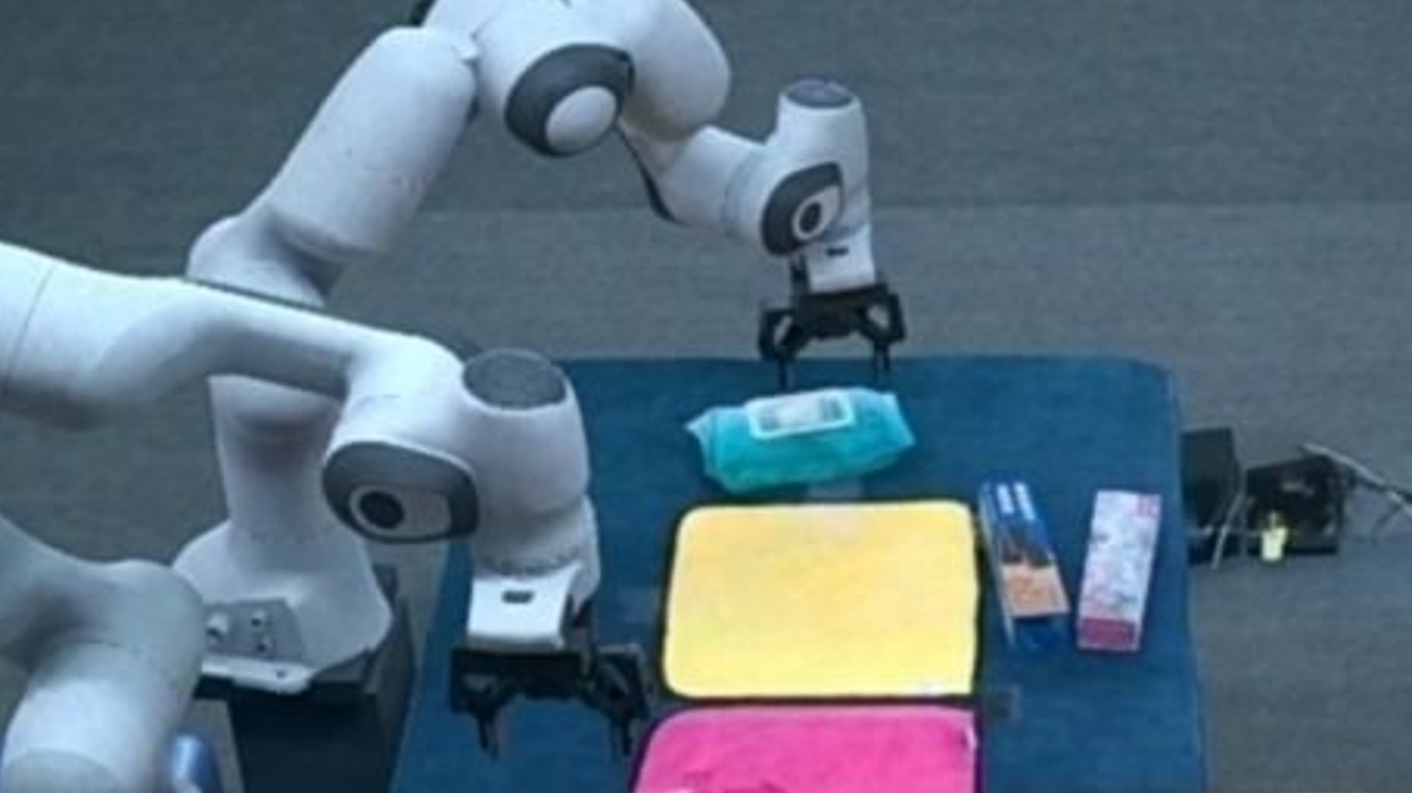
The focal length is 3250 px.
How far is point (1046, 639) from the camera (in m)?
2.968
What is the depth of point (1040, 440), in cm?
324.6
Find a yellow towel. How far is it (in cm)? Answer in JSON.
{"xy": [766, 639], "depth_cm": 299.1}
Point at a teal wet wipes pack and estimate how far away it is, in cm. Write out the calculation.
Pixel: (853, 418)
Endpoints: (702, 452), (904, 422)
Apparent size = sqrt((904 - 702)^2 + (452 - 422)^2) = 204 px
True size: about 20.4 cm
Distance = focal length * true size / apparent size = 3250 * 20.4 / 204 = 325.0 cm
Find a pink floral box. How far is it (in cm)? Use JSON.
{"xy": [1130, 527], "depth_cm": 307.0}
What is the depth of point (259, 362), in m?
2.283
